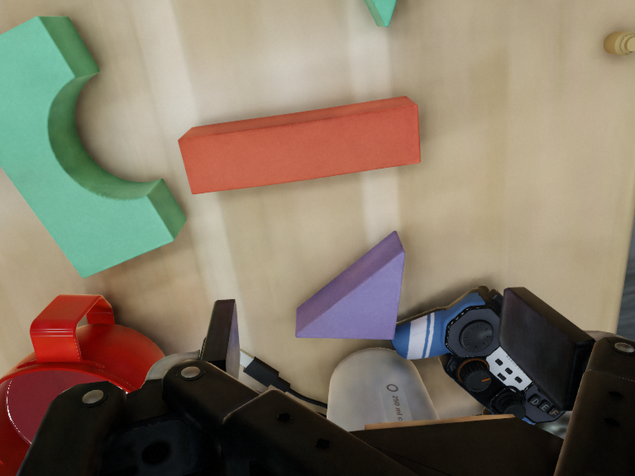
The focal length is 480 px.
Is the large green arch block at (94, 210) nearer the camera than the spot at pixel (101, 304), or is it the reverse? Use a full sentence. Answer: For the large green arch block at (94, 210) versus the spot at pixel (101, 304), closer to the camera is the large green arch block at (94, 210).
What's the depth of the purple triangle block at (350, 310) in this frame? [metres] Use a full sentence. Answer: The purple triangle block at (350, 310) lies at roughly 0.35 m from the camera.
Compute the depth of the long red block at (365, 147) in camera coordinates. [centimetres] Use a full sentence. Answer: Along the camera's viewing axis, the long red block at (365, 147) is 30 cm out.
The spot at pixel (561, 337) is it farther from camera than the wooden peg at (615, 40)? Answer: No
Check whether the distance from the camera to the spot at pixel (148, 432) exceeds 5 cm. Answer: Yes
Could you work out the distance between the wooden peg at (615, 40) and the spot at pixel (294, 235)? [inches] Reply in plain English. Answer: Straight-line distance, the wooden peg at (615, 40) to the spot at pixel (294, 235): 10 in.
